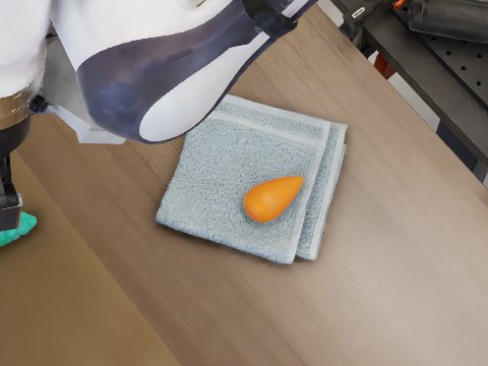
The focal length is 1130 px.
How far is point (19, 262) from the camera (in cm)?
109.0
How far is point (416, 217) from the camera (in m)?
1.253
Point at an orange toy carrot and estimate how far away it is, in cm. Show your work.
Pixel: (270, 205)
Endpoints: (250, 216), (290, 176)
Size in the image = √((290 - 250)² + (216 - 176)²) = 57 px
Actual size ≈ 6.3 cm
Distance = focal length × actual size / size in the image = 1130 × 6.3 / 57 = 124.9 cm
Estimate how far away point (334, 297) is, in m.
1.217
